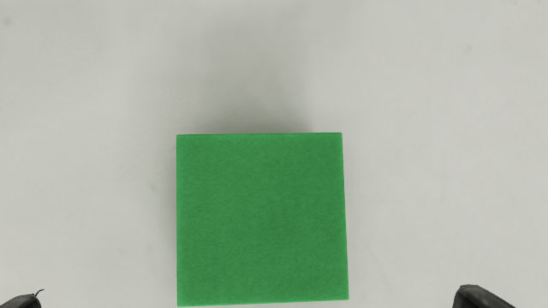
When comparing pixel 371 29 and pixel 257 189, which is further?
pixel 371 29

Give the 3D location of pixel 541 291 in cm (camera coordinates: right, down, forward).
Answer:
(10.7, 5.5, 20.8)

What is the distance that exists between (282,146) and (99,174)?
8.3cm

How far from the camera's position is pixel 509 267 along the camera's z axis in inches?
8.19

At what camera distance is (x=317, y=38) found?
8.39 inches

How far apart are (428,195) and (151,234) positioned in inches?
4.34

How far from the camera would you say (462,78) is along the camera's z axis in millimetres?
216

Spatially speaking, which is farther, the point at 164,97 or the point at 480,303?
the point at 164,97

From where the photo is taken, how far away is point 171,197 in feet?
0.659

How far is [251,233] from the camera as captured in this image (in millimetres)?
152

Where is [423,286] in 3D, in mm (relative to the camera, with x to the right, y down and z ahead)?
(59, 52, 205)

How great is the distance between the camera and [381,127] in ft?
0.692

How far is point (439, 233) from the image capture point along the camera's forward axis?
208 mm

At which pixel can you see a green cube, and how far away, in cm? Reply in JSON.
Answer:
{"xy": [234, 242], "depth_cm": 15.1}

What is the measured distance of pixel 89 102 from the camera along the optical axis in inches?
7.98

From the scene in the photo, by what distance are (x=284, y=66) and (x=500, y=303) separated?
5.19 inches

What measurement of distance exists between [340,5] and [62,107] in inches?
4.67

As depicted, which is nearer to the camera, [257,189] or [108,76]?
[257,189]
